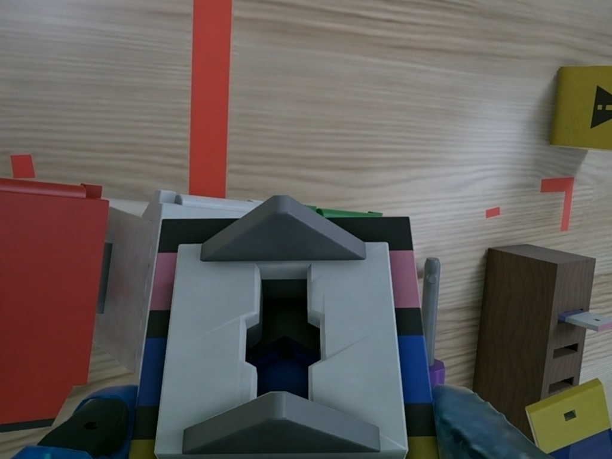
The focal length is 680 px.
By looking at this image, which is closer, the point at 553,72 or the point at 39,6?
the point at 39,6

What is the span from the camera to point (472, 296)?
0.467 m

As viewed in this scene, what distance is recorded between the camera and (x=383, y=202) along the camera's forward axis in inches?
15.70

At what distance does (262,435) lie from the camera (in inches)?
3.13

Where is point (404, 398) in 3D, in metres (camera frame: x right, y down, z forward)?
(0.015, 0.025, 0.100)

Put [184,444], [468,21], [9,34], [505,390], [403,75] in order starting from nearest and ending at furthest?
[184,444] → [9,34] → [403,75] → [468,21] → [505,390]

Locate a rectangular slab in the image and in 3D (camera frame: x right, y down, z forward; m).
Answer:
[587,317], at (0.181, 0.057, 0.435)

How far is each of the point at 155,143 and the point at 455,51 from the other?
0.206m

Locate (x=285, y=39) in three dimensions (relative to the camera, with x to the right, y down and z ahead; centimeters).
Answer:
(-1.0, -9.5, 33.7)

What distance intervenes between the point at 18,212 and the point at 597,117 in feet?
1.292

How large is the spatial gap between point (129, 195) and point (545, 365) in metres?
0.289

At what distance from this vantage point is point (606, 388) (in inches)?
24.07

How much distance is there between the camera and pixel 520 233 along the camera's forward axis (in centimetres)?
48.9

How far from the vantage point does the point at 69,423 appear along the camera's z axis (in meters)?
0.094

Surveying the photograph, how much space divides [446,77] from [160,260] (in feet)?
1.095

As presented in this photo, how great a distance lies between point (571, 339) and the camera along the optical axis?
1.477 feet

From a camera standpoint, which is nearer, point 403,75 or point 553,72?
point 403,75

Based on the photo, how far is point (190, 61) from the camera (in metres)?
0.308
